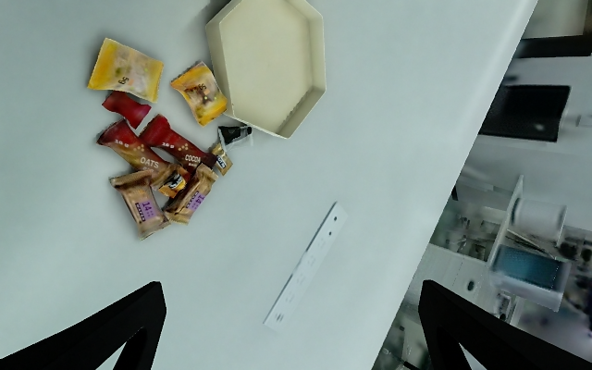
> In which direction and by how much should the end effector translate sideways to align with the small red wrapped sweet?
Probably 7.5in left.
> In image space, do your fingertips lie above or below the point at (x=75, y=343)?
The fingertips appear above the point at (x=75, y=343) in the image.
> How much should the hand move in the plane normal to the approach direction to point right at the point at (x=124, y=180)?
Move the gripper 7.7in left and 2.7in down.
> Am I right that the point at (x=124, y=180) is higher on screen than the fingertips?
Yes.
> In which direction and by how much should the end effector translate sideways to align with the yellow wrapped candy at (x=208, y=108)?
Probably 4.4in left.
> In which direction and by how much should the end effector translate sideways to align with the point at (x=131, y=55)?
Probably 6.6in left.
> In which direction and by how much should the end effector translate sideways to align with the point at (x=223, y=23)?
Probably 3.7in left.
